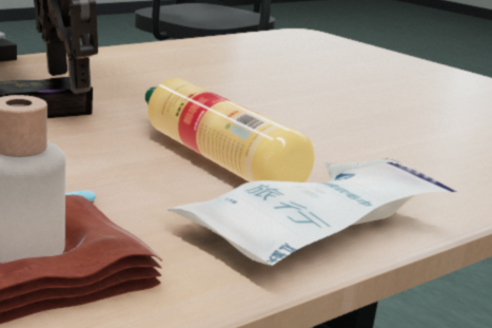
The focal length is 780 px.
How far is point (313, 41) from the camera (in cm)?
131.5
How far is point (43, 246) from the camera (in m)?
0.53
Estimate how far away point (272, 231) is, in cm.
55.6
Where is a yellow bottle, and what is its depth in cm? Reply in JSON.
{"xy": [261, 159], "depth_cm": 65.9}
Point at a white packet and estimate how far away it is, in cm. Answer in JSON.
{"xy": [256, 224], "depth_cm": 56.4}
